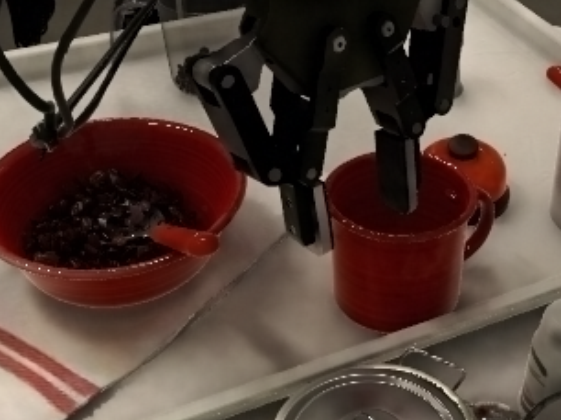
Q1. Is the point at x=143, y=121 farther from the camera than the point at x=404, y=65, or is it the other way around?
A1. point at x=143, y=121

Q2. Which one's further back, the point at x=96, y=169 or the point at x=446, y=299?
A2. point at x=96, y=169

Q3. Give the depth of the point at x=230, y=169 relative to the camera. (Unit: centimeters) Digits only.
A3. 64.7

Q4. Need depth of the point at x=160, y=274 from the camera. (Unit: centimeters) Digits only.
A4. 59.2

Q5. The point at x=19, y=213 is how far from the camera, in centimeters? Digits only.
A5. 65.8

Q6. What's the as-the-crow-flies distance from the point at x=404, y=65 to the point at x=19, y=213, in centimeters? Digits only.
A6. 32.3

